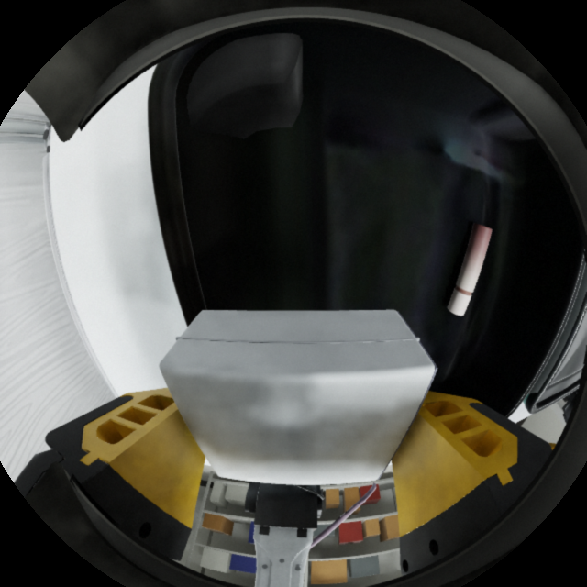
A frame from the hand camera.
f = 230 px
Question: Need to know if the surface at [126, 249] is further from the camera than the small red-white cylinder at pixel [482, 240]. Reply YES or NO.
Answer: YES

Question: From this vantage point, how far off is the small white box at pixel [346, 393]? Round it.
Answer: 5 centimetres

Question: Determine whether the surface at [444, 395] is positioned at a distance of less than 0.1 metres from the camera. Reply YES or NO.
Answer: YES

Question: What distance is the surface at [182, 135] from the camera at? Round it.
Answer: 10 centimetres

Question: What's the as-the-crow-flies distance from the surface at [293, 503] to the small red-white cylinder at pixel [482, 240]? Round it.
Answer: 32 centimetres

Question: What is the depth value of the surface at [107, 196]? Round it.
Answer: 18 centimetres

